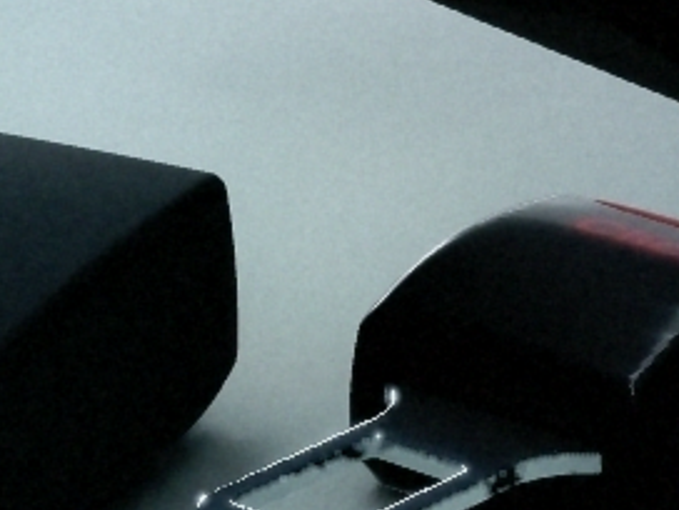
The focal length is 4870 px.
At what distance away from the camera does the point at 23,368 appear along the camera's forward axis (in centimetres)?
54.0

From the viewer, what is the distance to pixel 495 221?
57.3cm

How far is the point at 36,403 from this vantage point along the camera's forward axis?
0.54 metres

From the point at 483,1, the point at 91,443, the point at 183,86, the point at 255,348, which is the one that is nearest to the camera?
the point at 483,1

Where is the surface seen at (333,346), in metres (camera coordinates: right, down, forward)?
(-0.001, 0.012, 0.620)

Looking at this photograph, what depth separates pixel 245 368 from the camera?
2.008 feet

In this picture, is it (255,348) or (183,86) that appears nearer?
(255,348)

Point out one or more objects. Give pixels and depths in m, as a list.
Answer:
- black buckle extender (575, 358): 0.545 m

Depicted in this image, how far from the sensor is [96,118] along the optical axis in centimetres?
70.9

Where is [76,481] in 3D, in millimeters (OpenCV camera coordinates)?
(-30, 26, 555)

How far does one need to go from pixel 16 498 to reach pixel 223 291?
0.05 metres

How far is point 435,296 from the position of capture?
56.1cm

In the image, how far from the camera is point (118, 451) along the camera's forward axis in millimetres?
563

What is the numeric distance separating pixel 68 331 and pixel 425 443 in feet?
0.14

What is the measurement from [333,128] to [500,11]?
0.974 feet

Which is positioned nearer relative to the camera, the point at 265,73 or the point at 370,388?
the point at 370,388

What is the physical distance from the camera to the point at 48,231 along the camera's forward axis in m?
0.56

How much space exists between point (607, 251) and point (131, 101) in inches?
6.60
